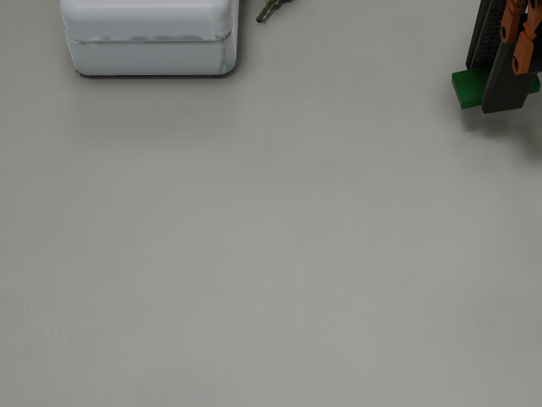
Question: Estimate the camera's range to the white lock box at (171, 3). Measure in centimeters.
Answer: approx. 77.9 cm

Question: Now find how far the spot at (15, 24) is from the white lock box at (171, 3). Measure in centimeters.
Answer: approx. 12.0 cm

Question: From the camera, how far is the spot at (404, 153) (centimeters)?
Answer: approx. 79.9 cm

